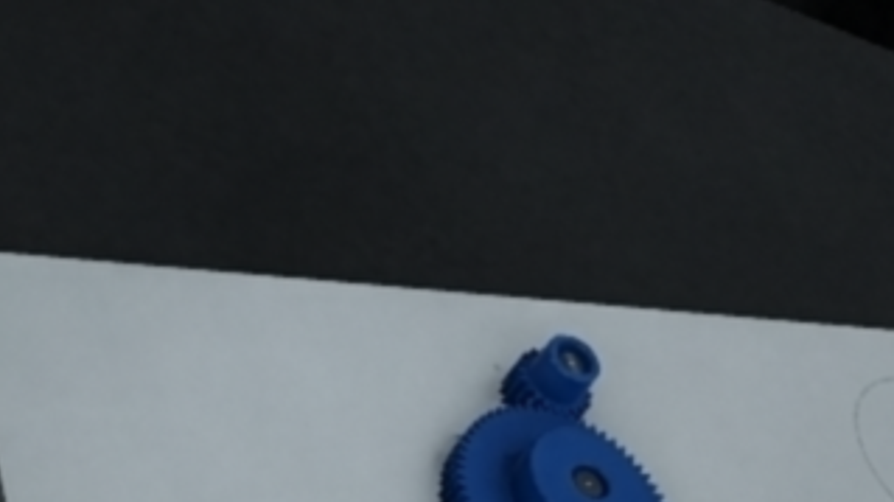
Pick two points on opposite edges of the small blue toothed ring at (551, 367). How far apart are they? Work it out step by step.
Physical span ≈ 1.9 cm
Edge pixels: (543, 407), (559, 333)
Span in the image = √((559 - 543)² + (407 - 333)²) = 76 px
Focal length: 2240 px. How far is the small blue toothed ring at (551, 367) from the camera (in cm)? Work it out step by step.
Depth = focal length · physical span / span in the image = 2240 · 1.9 / 76 = 56.0 cm
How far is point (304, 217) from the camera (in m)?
0.603
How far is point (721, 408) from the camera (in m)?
0.622
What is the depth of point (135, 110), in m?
0.600
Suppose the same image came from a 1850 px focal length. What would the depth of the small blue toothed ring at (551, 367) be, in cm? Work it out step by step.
Depth = focal length · physical span / span in the image = 1850 · 1.9 / 76 = 46.2 cm
